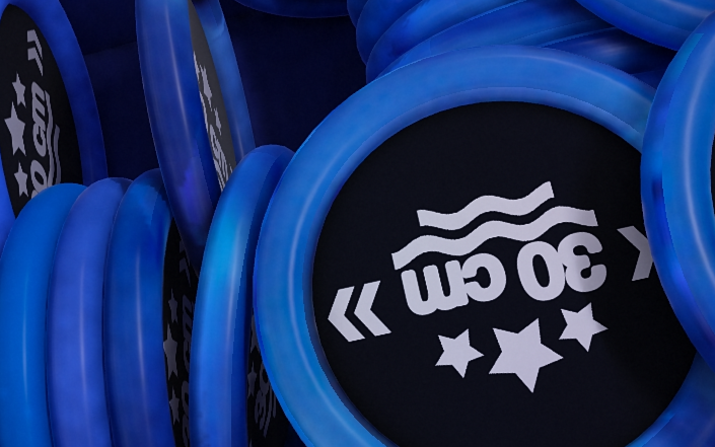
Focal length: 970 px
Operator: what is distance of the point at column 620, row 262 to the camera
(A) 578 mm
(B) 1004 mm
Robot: (A) 578 mm
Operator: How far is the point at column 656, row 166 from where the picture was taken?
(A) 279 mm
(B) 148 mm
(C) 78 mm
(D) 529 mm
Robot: (D) 529 mm
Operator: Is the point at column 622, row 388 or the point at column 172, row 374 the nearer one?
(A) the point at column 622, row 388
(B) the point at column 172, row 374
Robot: (A) the point at column 622, row 388
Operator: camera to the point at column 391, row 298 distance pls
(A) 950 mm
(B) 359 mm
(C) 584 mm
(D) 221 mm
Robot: (C) 584 mm
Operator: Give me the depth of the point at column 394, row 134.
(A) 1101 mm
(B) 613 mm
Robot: (B) 613 mm
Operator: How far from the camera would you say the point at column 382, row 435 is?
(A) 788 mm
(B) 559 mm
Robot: (B) 559 mm
